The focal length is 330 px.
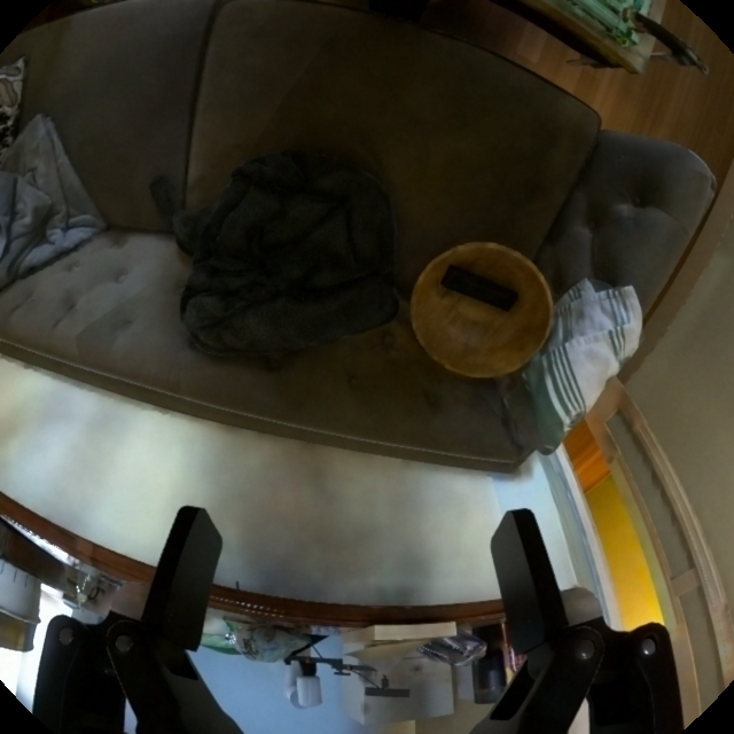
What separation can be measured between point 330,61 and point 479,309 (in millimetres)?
596

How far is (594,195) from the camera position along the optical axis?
0.483 meters

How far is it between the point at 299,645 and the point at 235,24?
107.5 centimetres

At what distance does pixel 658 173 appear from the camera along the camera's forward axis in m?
0.328

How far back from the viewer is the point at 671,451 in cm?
102.4

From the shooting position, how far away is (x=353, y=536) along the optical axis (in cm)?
56.5

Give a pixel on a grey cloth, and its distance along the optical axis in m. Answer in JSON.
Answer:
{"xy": [49, 189], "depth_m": 0.451}

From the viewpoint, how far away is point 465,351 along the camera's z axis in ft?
2.328

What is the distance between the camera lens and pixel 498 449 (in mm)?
655

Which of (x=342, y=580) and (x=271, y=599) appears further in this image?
(x=342, y=580)

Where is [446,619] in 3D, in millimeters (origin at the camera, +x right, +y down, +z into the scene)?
(127, 404, 414)

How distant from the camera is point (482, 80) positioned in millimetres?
415

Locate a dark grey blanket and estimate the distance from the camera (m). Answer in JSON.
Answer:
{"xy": [305, 276], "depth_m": 0.541}

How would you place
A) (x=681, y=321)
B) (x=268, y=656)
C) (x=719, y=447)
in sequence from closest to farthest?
(x=268, y=656) → (x=719, y=447) → (x=681, y=321)

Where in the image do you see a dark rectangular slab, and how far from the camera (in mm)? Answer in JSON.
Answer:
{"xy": [493, 298], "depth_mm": 656}

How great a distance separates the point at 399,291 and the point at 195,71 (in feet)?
2.179

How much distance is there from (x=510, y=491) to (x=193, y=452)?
0.744 meters

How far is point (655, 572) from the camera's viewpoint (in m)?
0.865

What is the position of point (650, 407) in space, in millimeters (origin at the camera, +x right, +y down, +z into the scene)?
(1388, 199, 1201)

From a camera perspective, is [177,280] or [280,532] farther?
[177,280]

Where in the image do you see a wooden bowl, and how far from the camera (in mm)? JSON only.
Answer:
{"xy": [492, 330], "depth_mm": 708}
